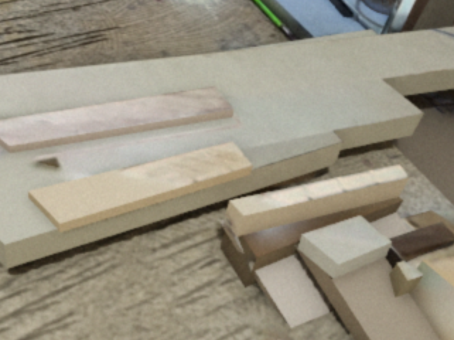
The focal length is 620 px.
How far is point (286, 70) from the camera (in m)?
0.597
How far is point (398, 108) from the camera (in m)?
0.581
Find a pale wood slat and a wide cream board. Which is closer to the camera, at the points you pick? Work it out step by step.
Pale wood slat: at (149, 187), depth ≈ 45.2 cm
Wide cream board: at (330, 101), depth ≈ 57.2 cm
Compare the depths: 45.2 < 57.2
Closer: pale wood slat
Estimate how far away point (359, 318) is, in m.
0.446
